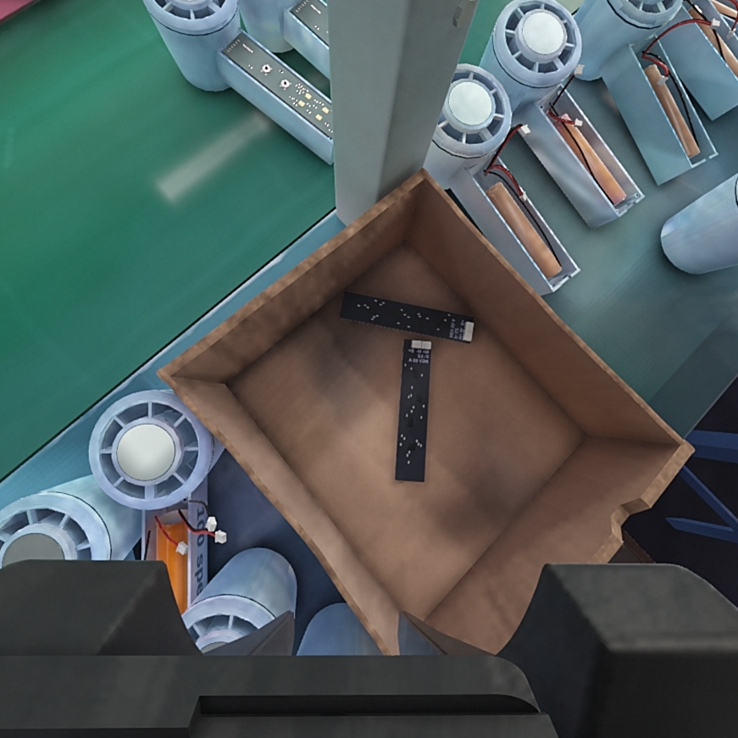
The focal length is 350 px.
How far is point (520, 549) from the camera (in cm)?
20.2
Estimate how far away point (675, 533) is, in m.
0.987
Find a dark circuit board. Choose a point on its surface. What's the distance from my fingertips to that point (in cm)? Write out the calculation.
Where the fingertips would meet: at (346, 621), depth ≈ 12.9 cm
Dark circuit board: at (406, 458), depth ≈ 23.0 cm
Forward = object depth - fingertip depth = 23.0 - 12.9 = 10.1 cm
Right of the fingertips ≈ 3.5 cm
Down from the fingertips ≈ -2.7 cm
Straight-line distance = √(forward² + right² + down²) = √(10.1² + 3.5² + (-2.7)²) = 11.0 cm
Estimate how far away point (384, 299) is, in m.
0.247
